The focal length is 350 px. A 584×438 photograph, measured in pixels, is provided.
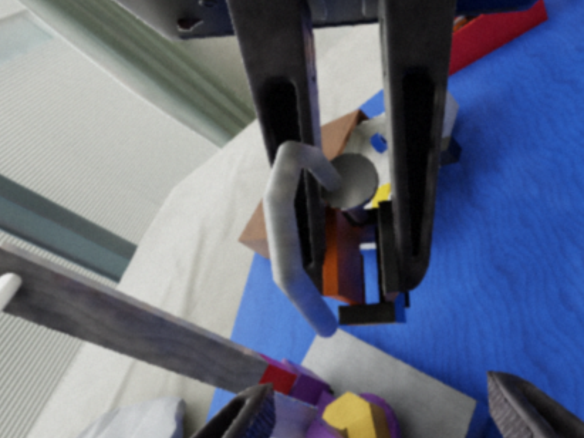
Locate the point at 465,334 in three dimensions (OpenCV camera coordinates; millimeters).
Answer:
(116, 75, 216)

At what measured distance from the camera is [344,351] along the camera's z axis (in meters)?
0.269

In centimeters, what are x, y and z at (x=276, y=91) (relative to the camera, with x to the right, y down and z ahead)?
(-0.2, -3.2, 8.8)

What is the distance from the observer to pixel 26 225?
135.7 cm

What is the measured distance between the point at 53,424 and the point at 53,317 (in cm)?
96.7

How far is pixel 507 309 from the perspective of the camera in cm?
20.1

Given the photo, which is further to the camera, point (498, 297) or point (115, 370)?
point (115, 370)

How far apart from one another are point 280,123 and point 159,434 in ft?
1.412

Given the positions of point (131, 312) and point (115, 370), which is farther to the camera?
point (115, 370)

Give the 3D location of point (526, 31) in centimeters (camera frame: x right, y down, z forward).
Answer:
(25.8, -20.3, 32.7)

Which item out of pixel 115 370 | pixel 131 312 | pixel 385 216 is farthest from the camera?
pixel 115 370

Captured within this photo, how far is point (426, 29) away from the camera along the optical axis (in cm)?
7.2

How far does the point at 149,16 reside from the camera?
105mm

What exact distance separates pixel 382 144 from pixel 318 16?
11.84 inches

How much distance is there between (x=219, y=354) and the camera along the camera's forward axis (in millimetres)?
219

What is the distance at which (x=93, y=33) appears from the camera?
1.663 meters

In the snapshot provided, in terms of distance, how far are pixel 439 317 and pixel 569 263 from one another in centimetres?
9.0

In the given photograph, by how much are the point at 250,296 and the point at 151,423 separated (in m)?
0.172

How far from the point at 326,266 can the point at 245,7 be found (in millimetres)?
64

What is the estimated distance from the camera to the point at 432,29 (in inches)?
2.83

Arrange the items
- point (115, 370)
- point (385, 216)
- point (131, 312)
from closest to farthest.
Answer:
point (385, 216) < point (131, 312) < point (115, 370)

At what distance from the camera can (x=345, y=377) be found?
255 mm
